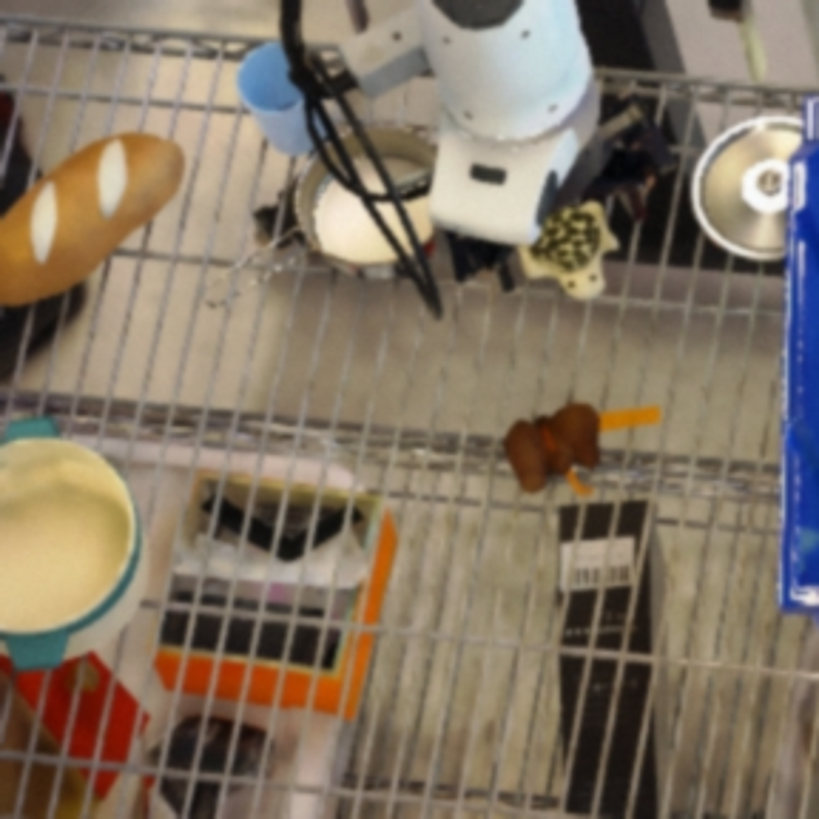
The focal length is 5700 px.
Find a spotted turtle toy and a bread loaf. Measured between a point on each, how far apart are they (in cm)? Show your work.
Spotted turtle toy: at (587, 237), depth: about 341.4 cm
Bread loaf: at (89, 197), depth: about 343.4 cm
Gap in the image plane: about 30.1 cm
Depth gap = 343.4 - 341.4 = 2.0 cm
Straight-line distance = sqrt(gap in the image plane^2 + depth gap^2) = sqrt(30.1^2 + 2.0^2) = 30.2 cm
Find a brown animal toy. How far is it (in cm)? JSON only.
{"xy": [575, 442], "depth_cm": 336.6}
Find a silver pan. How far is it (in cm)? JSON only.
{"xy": [348, 231], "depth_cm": 346.1}
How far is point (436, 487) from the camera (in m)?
4.041
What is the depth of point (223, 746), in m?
3.764
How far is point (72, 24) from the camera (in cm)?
354.6
